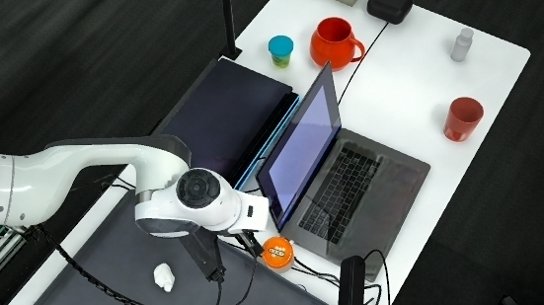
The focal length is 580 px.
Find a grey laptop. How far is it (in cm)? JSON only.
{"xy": [325, 212], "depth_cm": 143.9}
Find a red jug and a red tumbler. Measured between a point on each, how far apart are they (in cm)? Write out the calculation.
Red jug: pixel (337, 48), depth ≈ 158.2 cm
Red tumbler: pixel (470, 114), depth ≈ 151.4 cm
Offset across the image ≈ 38.5 cm
Depth offset = 158.2 - 151.4 = 6.8 cm
Total distance = √(offset across the image² + depth offset²) = √(38.5² + 6.8²) = 39.1 cm
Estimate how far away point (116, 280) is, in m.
1.40
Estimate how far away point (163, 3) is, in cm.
291.2
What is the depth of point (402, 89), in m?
1.62
